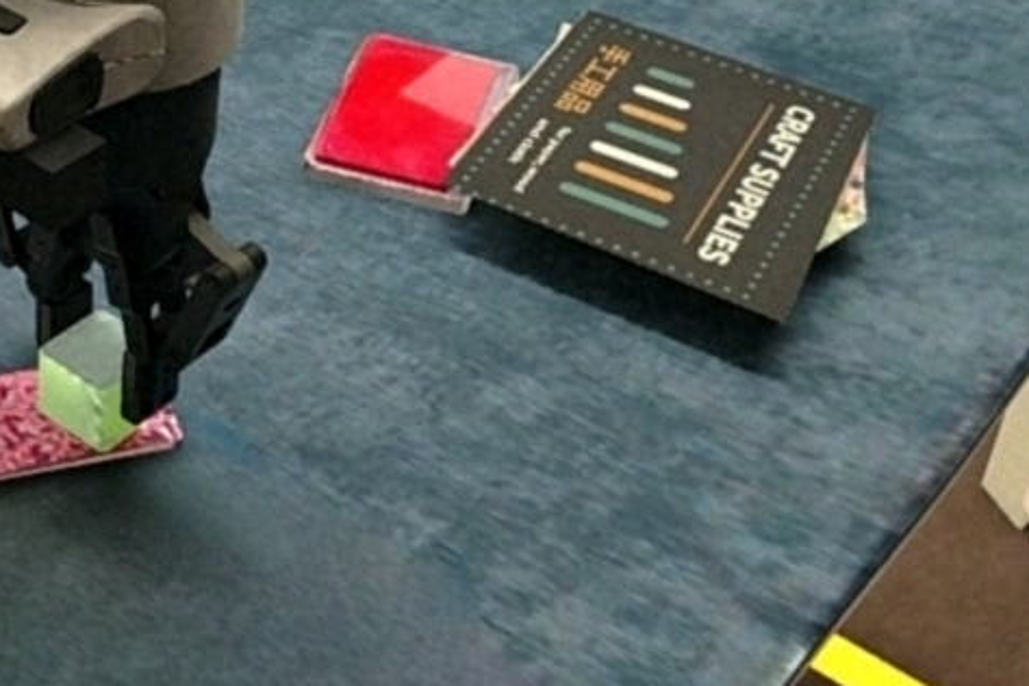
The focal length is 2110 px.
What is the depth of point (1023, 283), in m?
1.055
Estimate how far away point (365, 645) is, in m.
0.803
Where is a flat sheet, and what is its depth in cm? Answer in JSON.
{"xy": [836, 226], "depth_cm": 102.6}
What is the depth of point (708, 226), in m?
1.004
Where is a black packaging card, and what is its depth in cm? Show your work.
Position in the image: (593, 131)
Edge pixels: (519, 90), (831, 217)
Span in the image = √((831 - 519)² + (217 - 90)²) = 337 px
True span ≈ 17.3 cm
Distance from the camera = focal length · true span / span in the image = 2110 · 17.3 / 337 = 108.3 cm
